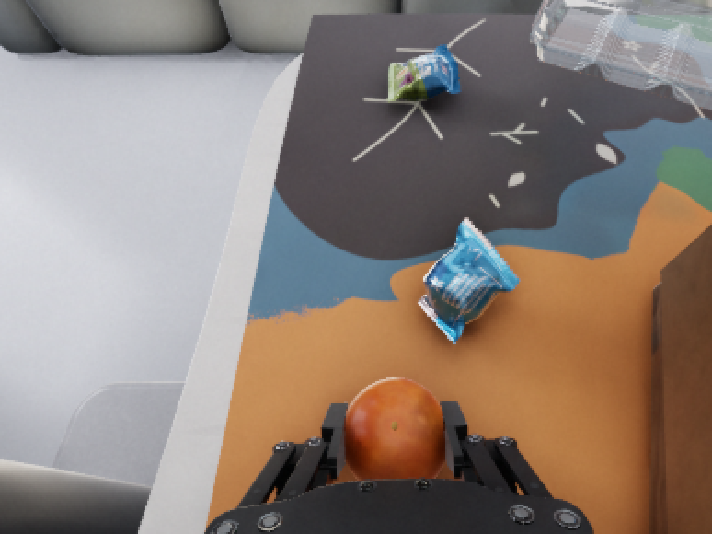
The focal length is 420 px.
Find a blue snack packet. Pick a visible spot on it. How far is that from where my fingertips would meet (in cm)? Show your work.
Where the fingertips would meet: at (394, 424), depth ≈ 16.8 cm
Blue snack packet: at (464, 275), depth ≈ 19.3 cm
Forward = object depth - fingertip depth = 19.3 - 16.8 = 2.5 cm
Right of the fingertips ≈ 3.3 cm
Down from the fingertips ≈ -5.9 cm
Total distance = √(forward² + right² + down²) = √(2.5² + 3.3² + (-5.9)²) = 7.2 cm
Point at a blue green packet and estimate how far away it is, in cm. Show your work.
Pixel: (420, 76)
Edge pixels: (388, 83), (457, 67)
Apparent span = √((457 - 388)² + (83 - 67)²) = 71 px
Real span ≈ 5.1 cm
Depth = focal length × real span / apparent span = 420 × 5.1 / 71 = 30.2 cm
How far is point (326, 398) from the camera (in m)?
0.19
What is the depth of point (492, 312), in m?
0.22
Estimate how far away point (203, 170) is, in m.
1.27
